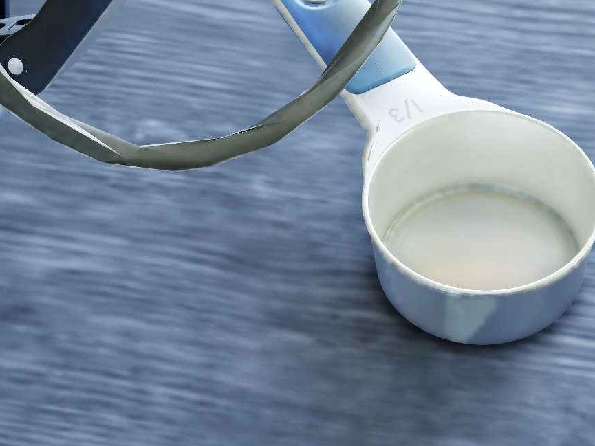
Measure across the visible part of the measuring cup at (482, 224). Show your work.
Actual size ≈ 7.0 cm
Endpoints: (363, 151), (580, 285)
Size in pixels = √((580 - 363)² + (285 - 151)²) = 255 px
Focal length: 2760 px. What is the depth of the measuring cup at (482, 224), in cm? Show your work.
Depth = focal length · actual size / size in pixels = 2760 · 7.0 / 255 = 75.8 cm
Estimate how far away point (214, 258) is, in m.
0.776
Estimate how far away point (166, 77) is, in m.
0.819
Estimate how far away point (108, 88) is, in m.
0.817
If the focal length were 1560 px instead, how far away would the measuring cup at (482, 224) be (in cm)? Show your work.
Depth = focal length · actual size / size in pixels = 1560 · 7.0 / 255 = 42.8 cm
